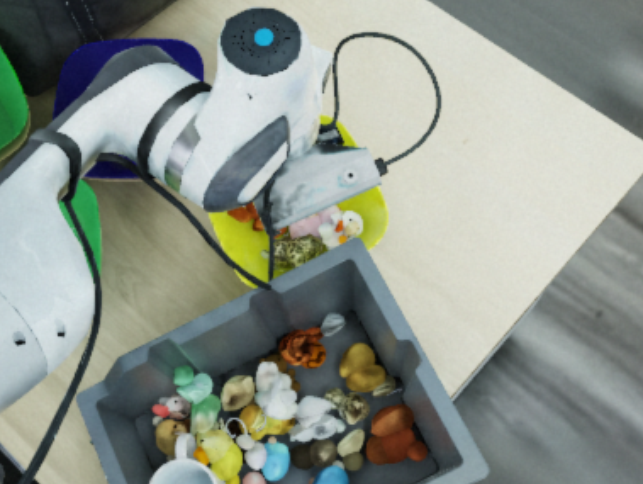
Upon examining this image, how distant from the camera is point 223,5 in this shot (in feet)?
3.87

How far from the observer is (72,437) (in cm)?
98.7

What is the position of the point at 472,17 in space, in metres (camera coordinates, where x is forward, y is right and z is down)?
(2.155, 0.378, -0.563)

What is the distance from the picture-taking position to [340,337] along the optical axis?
38.99 inches

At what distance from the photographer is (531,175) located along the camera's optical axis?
3.460 ft

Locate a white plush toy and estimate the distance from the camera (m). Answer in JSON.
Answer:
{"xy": [270, 386], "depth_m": 0.920}

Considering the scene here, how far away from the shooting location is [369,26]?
1.15 meters

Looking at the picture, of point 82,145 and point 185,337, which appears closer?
point 82,145

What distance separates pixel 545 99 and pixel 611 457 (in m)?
0.99

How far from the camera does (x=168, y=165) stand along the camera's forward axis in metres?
0.72

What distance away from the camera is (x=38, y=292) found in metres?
0.57

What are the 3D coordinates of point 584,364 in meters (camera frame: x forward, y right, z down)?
(1.840, 0.577, 0.271)

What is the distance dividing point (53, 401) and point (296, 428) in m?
0.32

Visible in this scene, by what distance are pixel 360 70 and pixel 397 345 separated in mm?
438

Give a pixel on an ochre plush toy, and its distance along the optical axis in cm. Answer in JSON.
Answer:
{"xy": [353, 362], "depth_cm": 94.3}

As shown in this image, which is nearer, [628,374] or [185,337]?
[185,337]

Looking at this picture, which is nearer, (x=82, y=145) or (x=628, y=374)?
(x=82, y=145)

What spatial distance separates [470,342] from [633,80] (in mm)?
1310

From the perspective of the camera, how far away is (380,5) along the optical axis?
45.50 inches

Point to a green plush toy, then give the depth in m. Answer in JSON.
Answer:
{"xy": [201, 408], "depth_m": 0.914}
